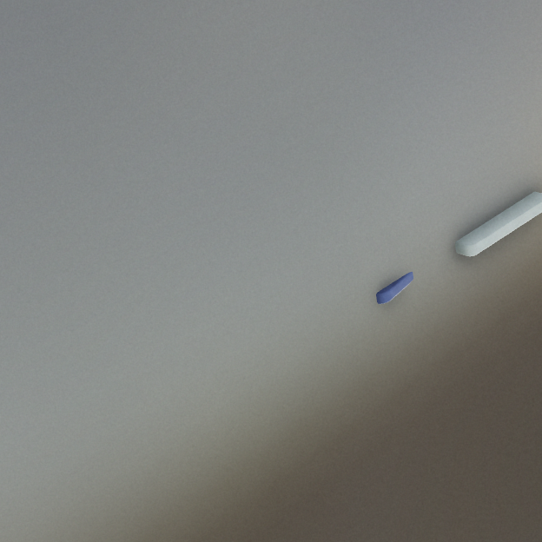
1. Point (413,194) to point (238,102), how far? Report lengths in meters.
0.130
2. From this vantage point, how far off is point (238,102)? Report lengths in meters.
0.456
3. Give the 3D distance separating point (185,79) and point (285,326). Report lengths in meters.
0.134
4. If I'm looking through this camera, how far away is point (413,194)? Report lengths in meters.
0.545
